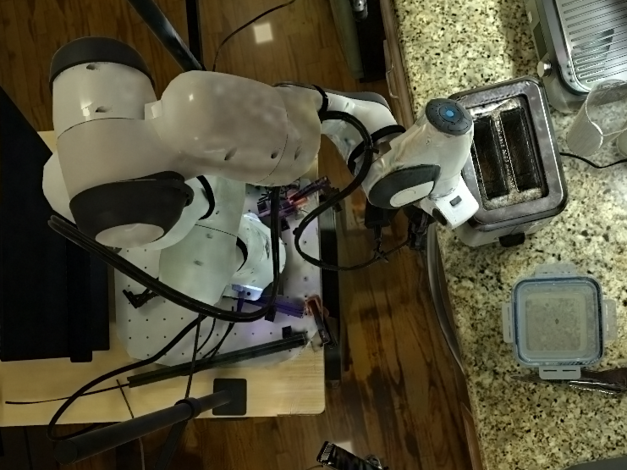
The physical width of the container lid at pixel (585, 306) comes out to 212 mm.
As the crow flies, the clear drinking glass at pixel (604, 100) to the container lid at pixel (585, 306) is 390 mm.
